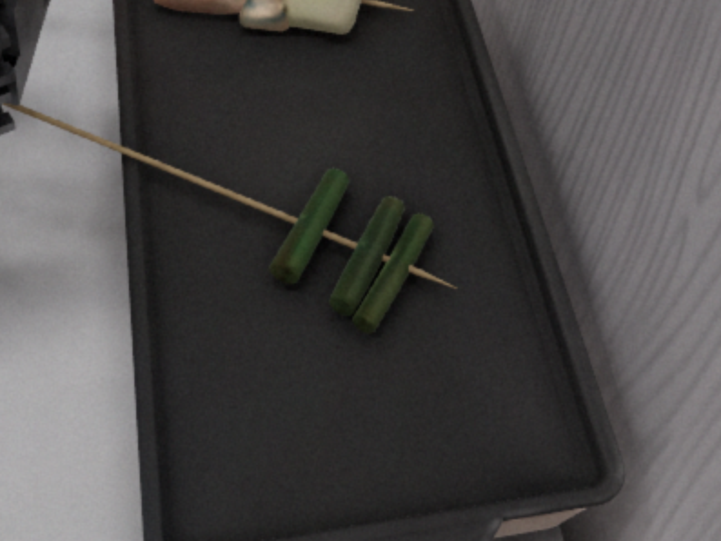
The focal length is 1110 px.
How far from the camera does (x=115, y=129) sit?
0.608 m

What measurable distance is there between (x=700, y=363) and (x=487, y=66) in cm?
23.0

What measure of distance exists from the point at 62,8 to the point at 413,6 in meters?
0.207

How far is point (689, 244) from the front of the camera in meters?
0.403

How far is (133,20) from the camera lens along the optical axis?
0.569m

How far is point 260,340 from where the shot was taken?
473 mm

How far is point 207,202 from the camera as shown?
512 millimetres

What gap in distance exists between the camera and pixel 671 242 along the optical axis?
418mm

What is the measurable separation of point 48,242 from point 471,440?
239 mm

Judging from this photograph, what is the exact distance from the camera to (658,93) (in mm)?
422

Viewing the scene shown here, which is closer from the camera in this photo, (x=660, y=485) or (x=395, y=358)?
(x=660, y=485)

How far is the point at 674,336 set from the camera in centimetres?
41.9

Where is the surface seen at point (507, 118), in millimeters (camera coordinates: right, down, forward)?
(74, -76, 550)

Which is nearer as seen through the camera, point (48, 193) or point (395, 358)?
point (395, 358)

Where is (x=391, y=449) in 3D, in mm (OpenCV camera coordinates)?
(13, 72, 451)

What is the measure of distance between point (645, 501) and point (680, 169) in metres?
0.141

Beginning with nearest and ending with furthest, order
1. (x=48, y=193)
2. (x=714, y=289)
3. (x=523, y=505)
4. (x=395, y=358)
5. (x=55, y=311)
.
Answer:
(x=714, y=289)
(x=523, y=505)
(x=395, y=358)
(x=55, y=311)
(x=48, y=193)
